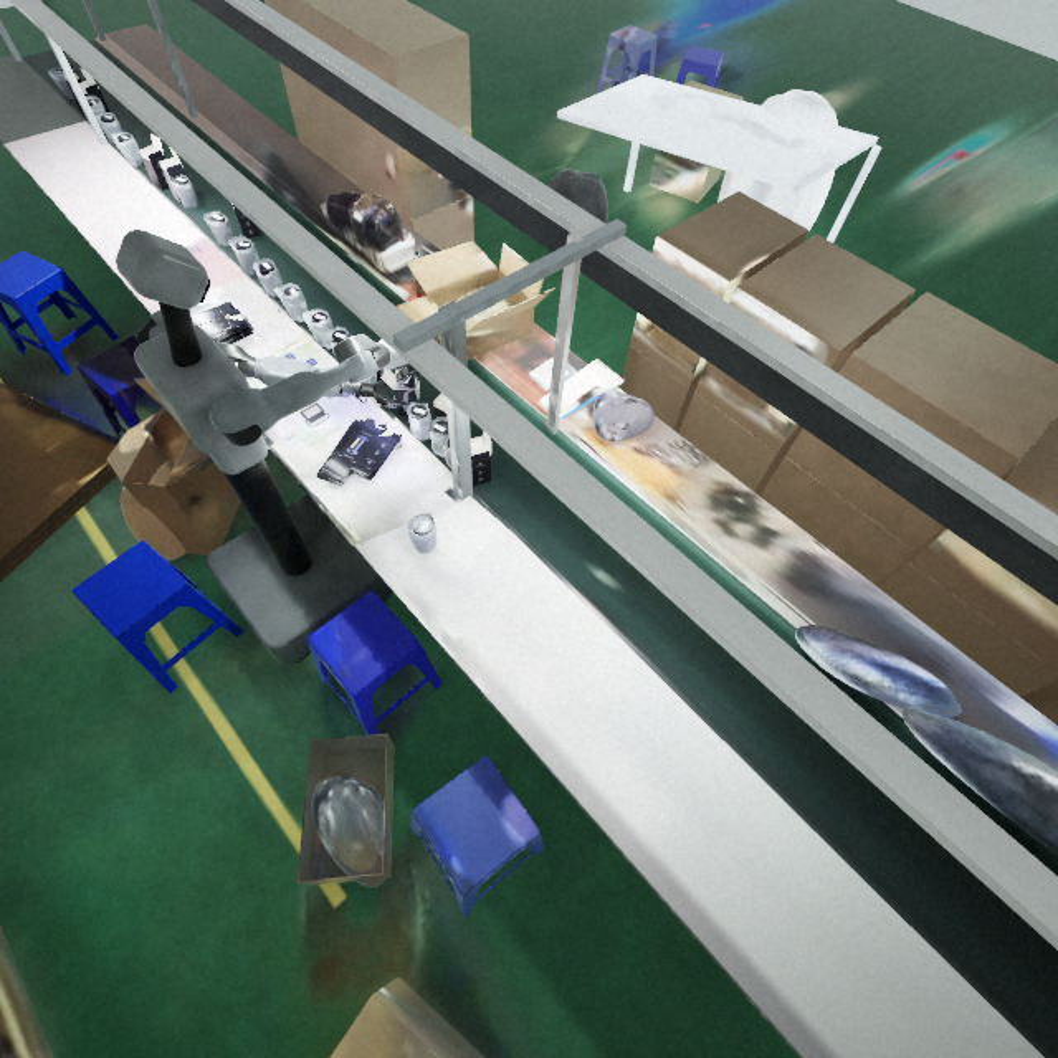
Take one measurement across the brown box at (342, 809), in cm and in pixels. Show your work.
Actual size ~ 31.0 cm
Edge pixels: (304, 808), (393, 811)
Size in pixels = sqrt((393 - 304)**2 + (811 - 808)**2) = 89 px
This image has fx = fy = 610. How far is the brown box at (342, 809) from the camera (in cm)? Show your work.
Distance from the camera = focal length * actual size / size in pixels = 610 * 31.0 / 89 = 212.5 cm
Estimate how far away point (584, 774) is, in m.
1.679
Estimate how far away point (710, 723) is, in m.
1.792
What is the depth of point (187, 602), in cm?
233.4
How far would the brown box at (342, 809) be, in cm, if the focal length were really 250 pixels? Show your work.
Distance from the camera = focal length * actual size / size in pixels = 250 * 31.0 / 89 = 87.1 cm
